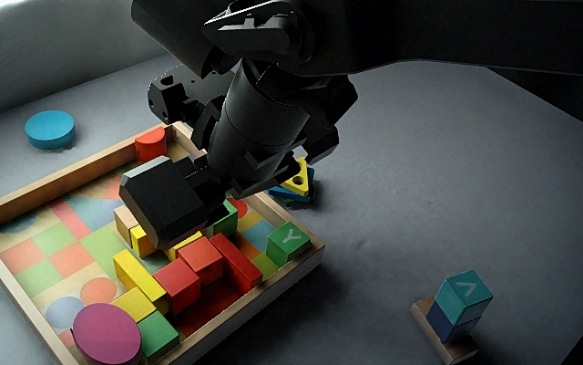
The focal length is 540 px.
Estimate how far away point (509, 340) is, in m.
0.49
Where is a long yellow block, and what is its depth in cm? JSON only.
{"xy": [129, 270], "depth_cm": 45.5}
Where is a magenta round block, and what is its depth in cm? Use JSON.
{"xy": [98, 322], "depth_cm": 40.3}
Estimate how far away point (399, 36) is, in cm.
26.9
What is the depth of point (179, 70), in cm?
42.6
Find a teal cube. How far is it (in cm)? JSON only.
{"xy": [470, 296], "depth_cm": 42.7}
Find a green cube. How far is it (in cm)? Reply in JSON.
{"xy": [289, 240], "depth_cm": 49.5}
